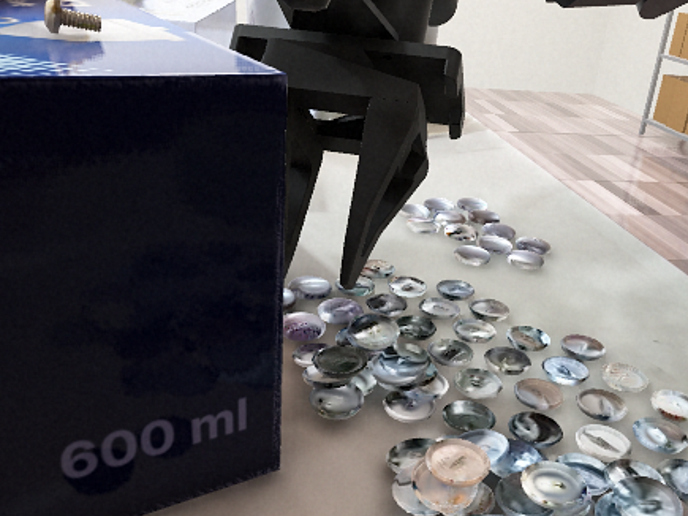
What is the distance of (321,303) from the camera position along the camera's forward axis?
1.109ft

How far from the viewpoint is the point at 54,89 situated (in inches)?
6.19

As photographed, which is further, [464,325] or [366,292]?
[366,292]

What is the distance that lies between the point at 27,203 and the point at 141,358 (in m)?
0.05

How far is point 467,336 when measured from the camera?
321 mm

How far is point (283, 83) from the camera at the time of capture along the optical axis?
0.598 feet

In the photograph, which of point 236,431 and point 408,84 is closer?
point 236,431

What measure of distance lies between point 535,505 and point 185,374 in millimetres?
112

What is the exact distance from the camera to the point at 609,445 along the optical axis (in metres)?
0.25

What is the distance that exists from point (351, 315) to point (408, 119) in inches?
3.70

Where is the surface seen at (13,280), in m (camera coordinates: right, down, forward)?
(-0.075, 0.006, 0.168)

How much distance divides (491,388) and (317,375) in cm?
7.1

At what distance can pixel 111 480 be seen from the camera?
20.2 cm

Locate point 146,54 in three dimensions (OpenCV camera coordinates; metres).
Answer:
(-0.051, -0.053, 0.192)

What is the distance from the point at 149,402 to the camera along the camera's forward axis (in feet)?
0.65

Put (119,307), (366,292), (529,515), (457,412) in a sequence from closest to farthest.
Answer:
(119,307)
(529,515)
(457,412)
(366,292)

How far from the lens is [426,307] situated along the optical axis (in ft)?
1.13
